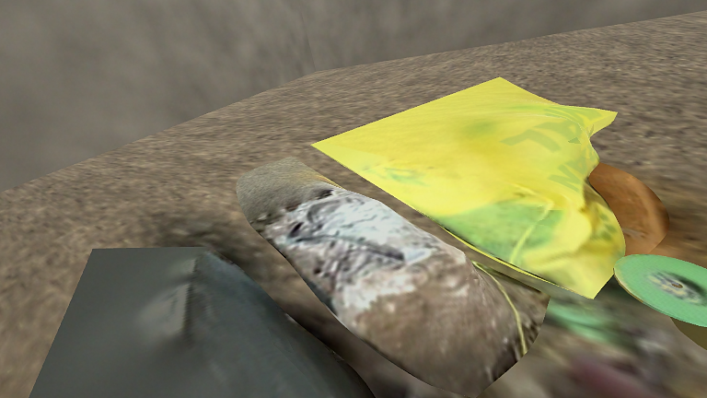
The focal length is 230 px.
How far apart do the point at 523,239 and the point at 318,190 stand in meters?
0.348

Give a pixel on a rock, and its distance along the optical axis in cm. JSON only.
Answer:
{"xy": [467, 350], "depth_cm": 25.7}

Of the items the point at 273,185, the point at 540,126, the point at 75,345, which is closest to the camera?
the point at 75,345

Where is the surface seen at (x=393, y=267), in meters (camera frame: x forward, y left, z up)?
(0.300, -0.052, -0.089)

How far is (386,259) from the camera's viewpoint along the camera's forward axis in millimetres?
309

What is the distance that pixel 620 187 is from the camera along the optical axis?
443 mm

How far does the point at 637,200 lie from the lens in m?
0.410

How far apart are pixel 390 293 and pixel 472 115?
460 millimetres

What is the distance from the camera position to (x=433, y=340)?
25.7 cm

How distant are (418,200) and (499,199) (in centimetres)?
12.7

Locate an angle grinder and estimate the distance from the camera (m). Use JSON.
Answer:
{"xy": [658, 270], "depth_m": 0.275}

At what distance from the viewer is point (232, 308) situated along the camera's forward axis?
0.341m

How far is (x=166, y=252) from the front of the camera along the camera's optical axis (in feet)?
1.628

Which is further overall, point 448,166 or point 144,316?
point 448,166

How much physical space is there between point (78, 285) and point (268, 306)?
363 mm

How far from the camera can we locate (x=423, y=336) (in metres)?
0.258

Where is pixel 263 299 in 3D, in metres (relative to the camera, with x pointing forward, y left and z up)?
(0.380, 0.148, -0.166)

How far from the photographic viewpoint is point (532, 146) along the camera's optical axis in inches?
16.04

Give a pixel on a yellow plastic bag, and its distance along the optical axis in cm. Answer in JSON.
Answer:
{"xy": [461, 174], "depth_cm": 41.7}

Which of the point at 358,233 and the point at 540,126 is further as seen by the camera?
the point at 540,126
